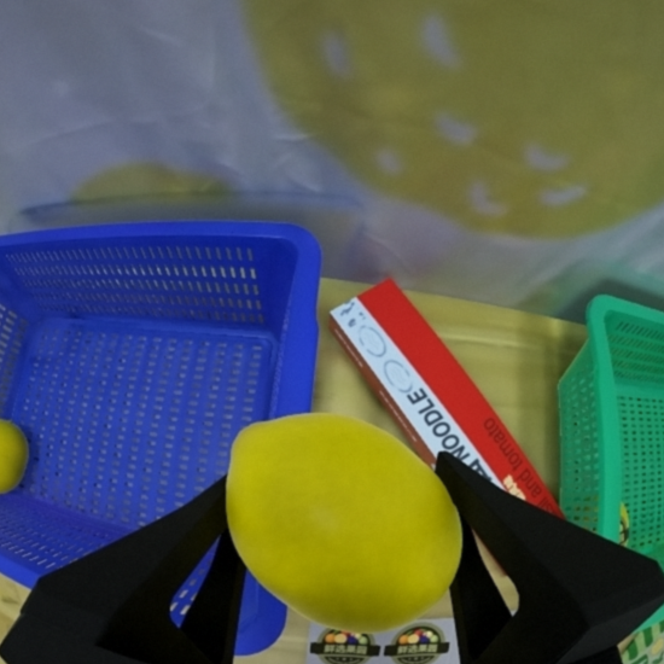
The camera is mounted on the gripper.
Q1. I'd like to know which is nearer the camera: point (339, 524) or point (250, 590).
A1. point (339, 524)

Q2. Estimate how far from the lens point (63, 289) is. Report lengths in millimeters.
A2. 273

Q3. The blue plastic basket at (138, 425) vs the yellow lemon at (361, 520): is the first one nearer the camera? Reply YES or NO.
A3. NO

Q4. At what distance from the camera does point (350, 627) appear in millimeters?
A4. 66

